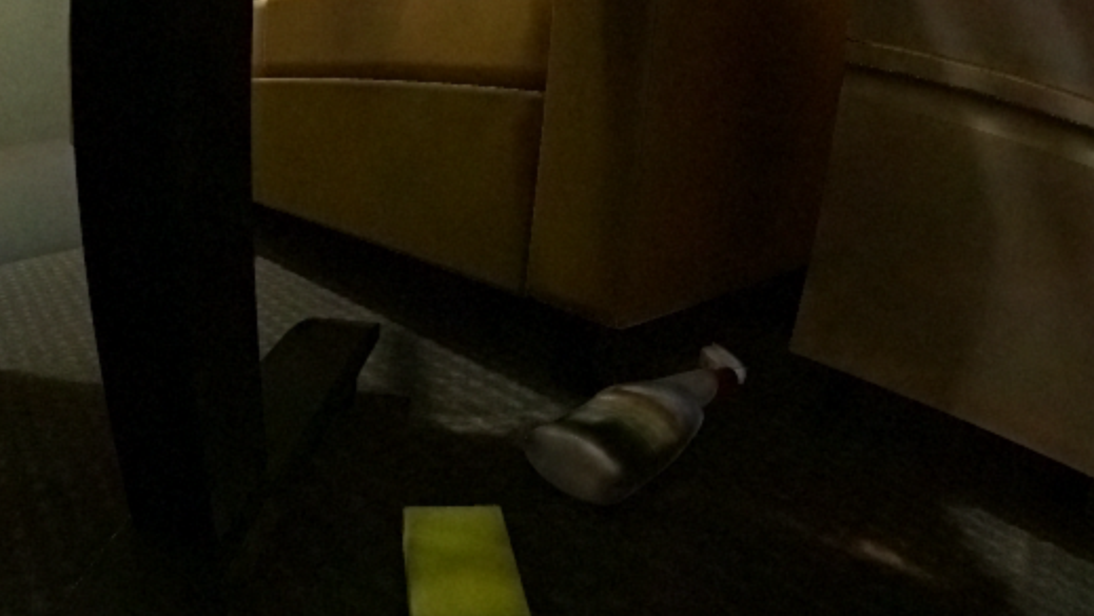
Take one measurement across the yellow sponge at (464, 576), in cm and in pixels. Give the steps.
Physical span ≈ 6.8 cm
Opposite edges: (406, 582), (518, 572)
Apparent span = √((518 − 406)² + (582 − 572)²) = 112 px
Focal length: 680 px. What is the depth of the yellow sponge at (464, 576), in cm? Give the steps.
Distance from the camera = focal length × physical span / apparent span = 680 × 6.8 / 112 = 41.3 cm
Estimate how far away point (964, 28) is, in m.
0.387
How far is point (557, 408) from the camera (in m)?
0.645
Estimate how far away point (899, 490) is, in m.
0.536
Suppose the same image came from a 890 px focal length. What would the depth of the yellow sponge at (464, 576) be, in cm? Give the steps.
Distance from the camera = focal length × physical span / apparent span = 890 × 6.8 / 112 = 54.0 cm
